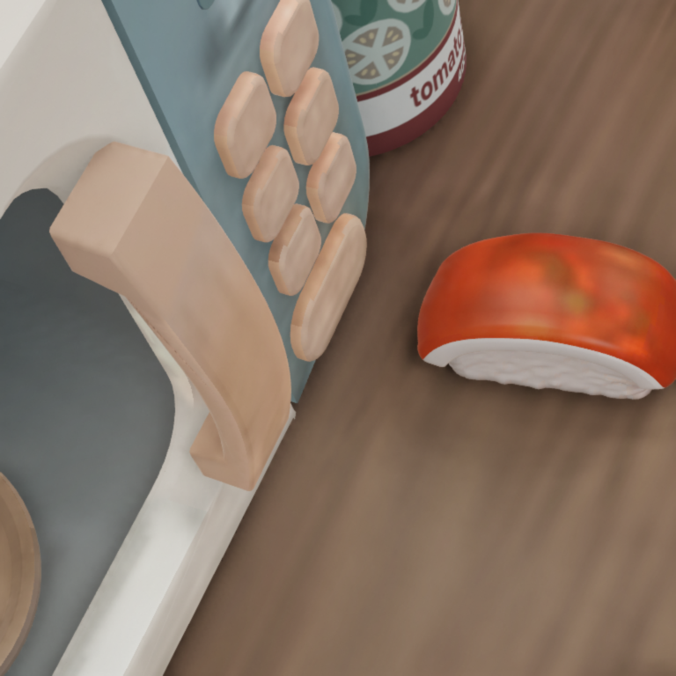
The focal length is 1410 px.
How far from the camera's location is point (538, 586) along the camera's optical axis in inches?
12.03

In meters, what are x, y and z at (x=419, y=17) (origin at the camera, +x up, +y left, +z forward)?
(0.077, -0.020, 0.340)

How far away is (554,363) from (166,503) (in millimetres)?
91

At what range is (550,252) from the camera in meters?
0.312

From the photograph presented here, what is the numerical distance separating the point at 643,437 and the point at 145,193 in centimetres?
14.4

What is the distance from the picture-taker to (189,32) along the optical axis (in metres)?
0.245

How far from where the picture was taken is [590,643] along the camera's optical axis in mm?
297

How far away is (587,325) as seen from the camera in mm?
302

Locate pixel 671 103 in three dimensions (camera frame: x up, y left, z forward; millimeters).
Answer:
(61, -86, 364)

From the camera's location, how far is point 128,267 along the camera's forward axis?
22.3 cm

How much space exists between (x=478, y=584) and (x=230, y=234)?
95 millimetres

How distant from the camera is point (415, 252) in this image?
1.164ft

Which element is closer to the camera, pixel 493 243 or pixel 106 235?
pixel 106 235

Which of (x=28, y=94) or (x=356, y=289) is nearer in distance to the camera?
(x=28, y=94)

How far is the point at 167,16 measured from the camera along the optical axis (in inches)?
9.31

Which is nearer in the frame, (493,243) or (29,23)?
(29,23)

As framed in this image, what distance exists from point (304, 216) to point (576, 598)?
3.98 inches

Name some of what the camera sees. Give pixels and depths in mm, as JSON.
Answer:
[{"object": "red toy", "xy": [555, 337], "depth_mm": 303}]
